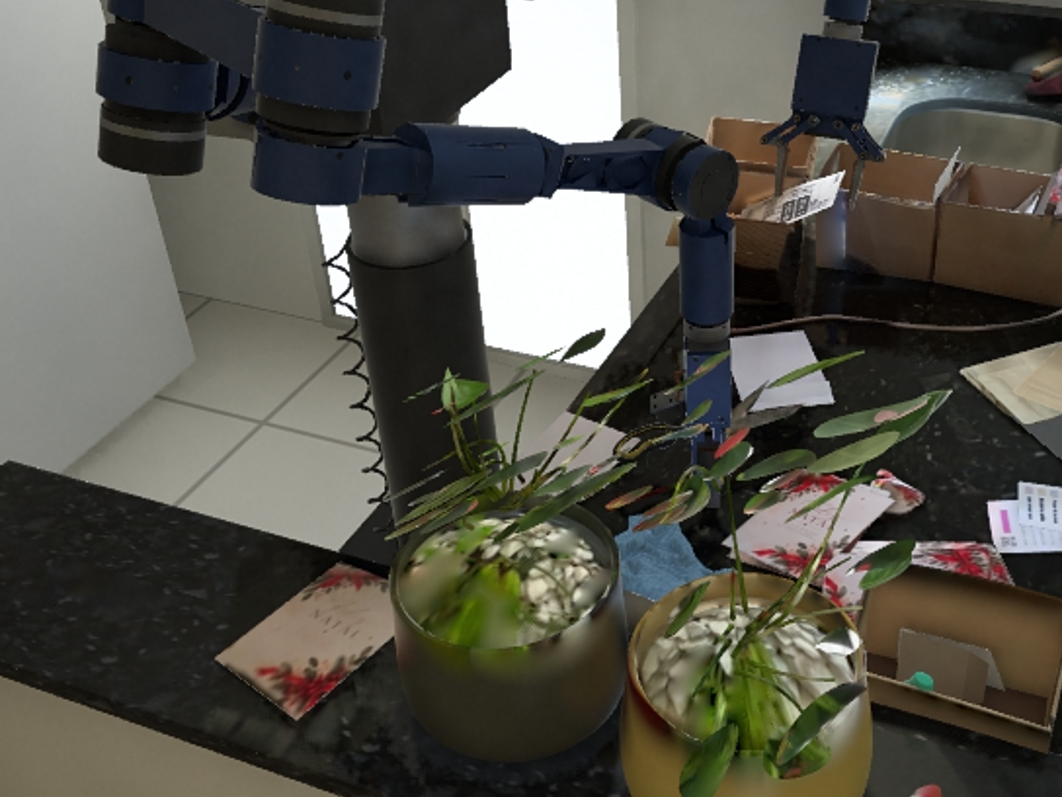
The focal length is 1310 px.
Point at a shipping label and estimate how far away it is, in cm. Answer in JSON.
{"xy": [787, 208], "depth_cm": 162.8}
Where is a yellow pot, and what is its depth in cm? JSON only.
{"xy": [721, 657], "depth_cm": 88.8}
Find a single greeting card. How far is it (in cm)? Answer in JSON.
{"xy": [303, 653], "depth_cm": 106.9}
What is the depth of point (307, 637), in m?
1.084
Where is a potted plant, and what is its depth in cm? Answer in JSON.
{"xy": [498, 665], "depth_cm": 89.8}
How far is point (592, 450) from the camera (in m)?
1.408
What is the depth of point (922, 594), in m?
1.099
